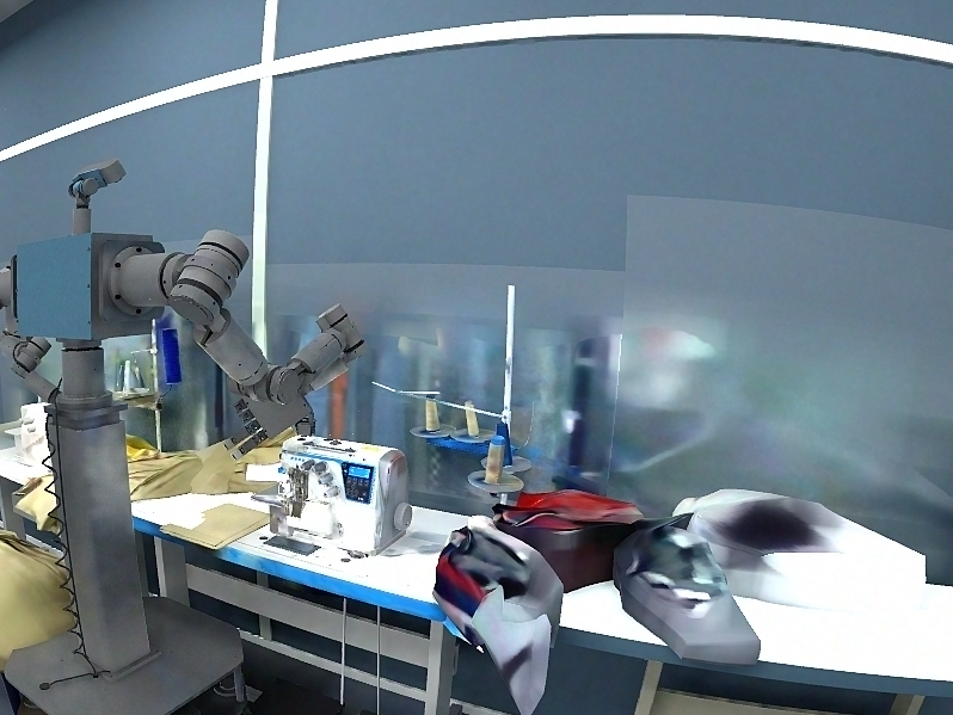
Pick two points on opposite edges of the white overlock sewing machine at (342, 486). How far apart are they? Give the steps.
True size ≈ 26.1 cm
Endpoints: (333, 546), (349, 441)
Size in the image = √((349 - 333)² + (546 - 441)²) = 106 px
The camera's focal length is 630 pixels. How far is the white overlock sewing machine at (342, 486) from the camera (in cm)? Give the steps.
Depth = focal length × true size / size in the image = 630 × 26.1 / 106 = 155.1 cm
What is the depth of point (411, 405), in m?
1.830
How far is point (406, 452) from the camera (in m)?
1.864
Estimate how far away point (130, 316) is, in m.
1.177
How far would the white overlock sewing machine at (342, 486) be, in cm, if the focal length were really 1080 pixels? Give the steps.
Depth = focal length × true size / size in the image = 1080 × 26.1 / 106 = 265.9 cm
